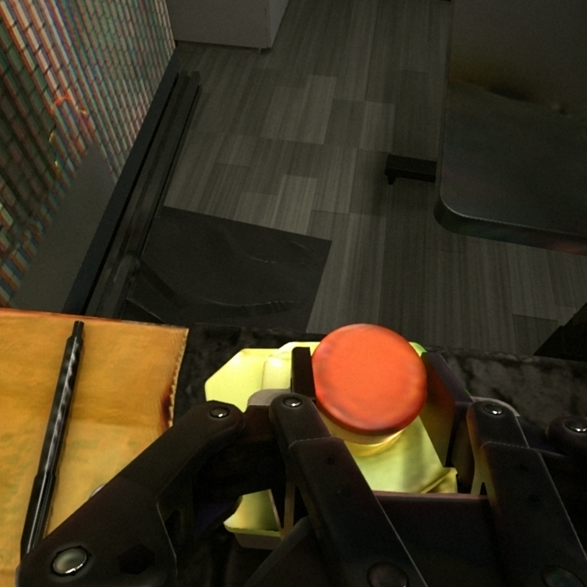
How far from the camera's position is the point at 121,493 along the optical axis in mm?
87

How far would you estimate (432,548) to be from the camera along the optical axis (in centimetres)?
8.2

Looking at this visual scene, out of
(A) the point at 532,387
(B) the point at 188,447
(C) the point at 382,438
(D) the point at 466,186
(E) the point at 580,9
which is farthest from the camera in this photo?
(E) the point at 580,9

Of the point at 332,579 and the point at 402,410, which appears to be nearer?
the point at 332,579

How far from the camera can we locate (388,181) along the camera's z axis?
5.397ft

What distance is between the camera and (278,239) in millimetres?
1498

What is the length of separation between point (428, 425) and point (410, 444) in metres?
0.024

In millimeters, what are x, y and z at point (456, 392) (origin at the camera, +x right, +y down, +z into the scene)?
(47, 29, 136)

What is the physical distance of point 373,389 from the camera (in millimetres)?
154

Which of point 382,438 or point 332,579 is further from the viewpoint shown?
point 382,438

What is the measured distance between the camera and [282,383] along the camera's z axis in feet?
0.611

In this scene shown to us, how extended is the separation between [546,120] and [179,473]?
421 millimetres

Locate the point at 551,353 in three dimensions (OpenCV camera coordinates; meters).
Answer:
(0.389, 0.090, 0.710)

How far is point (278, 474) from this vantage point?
4.72 inches

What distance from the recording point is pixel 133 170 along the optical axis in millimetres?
1518

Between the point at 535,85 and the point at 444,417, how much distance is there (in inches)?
15.81

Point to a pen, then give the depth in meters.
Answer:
(34,509), 0.235 meters

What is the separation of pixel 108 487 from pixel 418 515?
59 mm
